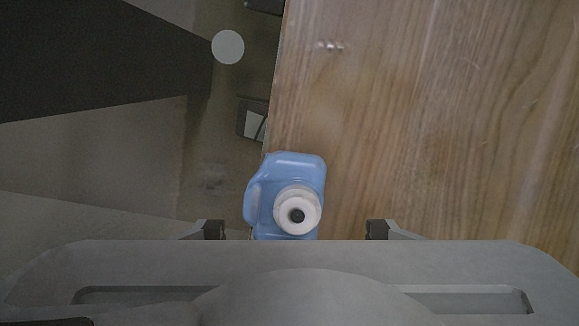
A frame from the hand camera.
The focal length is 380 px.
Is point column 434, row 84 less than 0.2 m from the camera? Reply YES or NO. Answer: NO
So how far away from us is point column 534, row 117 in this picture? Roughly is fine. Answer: 29 cm
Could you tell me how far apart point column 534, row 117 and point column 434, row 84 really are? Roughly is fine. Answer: 8 cm
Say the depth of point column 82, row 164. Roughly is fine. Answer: 120 cm
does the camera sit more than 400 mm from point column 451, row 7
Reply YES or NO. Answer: NO
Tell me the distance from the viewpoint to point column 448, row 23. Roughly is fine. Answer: 28 cm
